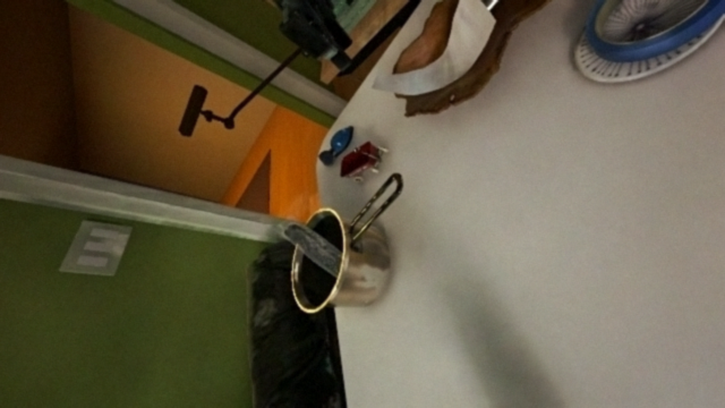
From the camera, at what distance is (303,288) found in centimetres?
48.4

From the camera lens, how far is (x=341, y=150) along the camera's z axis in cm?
68.0

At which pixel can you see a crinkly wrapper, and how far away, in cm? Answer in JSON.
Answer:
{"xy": [310, 239], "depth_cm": 48.2}

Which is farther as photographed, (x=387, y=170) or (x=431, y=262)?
(x=387, y=170)

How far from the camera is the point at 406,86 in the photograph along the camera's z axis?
46.6cm

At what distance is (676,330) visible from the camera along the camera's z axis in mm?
203

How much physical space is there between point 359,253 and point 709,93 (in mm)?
381

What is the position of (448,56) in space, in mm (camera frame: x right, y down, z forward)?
(139, -241, 445)

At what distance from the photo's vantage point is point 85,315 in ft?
2.465

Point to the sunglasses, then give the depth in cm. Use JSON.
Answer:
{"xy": [343, 137], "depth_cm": 67.1}

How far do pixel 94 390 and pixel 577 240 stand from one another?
1.065 m

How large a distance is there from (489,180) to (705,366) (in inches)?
9.04

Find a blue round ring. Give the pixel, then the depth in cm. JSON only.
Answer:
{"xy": [607, 53], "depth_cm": 26.6}

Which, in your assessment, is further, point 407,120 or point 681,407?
point 407,120

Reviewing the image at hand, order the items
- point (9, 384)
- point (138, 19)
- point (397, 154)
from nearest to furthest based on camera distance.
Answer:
point (397, 154) < point (9, 384) < point (138, 19)

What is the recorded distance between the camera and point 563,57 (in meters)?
0.321

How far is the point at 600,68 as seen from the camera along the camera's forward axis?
0.280 meters

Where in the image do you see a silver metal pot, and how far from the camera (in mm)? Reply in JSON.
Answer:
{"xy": [315, 281], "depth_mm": 512}

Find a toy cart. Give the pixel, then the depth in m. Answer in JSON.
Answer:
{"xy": [367, 156], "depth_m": 0.552}

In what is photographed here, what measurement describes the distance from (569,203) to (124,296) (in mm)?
1112

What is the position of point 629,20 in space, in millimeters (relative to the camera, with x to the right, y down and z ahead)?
(265, -182, 272)

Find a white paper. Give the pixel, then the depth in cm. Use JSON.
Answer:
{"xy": [463, 40], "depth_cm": 39.8}

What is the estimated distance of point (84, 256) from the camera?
816mm
